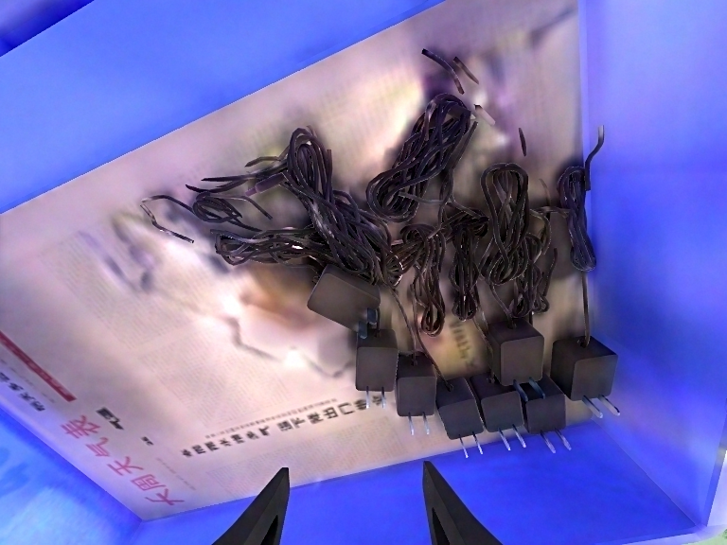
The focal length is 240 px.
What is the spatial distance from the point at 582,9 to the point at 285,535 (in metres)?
0.496

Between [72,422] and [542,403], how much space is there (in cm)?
47.2

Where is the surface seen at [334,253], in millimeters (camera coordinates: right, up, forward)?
(-20, 13, 169)

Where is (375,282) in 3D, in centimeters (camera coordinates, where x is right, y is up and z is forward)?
(0.9, -0.8, 18.9)

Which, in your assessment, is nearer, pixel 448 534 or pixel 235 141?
pixel 448 534

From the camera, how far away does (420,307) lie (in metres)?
0.206

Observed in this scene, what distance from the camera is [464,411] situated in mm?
214

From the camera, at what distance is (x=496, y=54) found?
0.469 ft

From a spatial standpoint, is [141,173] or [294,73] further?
[141,173]

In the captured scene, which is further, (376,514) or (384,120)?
(376,514)

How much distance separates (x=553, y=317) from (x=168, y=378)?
1.178 feet

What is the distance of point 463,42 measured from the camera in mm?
141

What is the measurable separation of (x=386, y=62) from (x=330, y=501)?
0.411 metres

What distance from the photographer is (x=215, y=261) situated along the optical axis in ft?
0.631

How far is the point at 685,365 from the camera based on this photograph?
0.148m

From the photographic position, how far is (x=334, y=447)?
0.273 m

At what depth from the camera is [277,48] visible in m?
0.128
